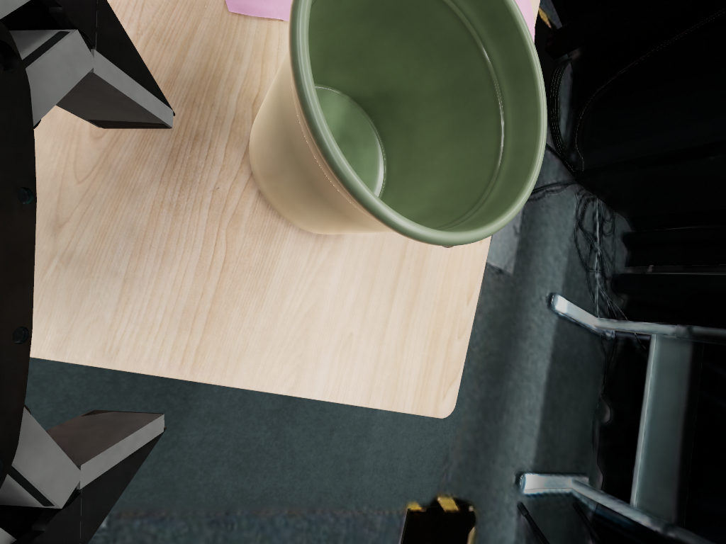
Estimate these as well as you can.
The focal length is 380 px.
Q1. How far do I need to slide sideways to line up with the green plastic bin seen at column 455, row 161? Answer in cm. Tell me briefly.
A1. From here, 15.7 cm right.

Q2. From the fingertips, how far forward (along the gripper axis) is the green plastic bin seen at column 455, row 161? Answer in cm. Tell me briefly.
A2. Something like 22.6 cm.

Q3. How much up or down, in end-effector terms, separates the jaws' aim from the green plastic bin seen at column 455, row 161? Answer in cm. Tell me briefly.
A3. Should be 11.1 cm up.

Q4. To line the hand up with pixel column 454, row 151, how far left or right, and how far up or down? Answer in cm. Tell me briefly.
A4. 15.7 cm right and 12.1 cm up should do it.

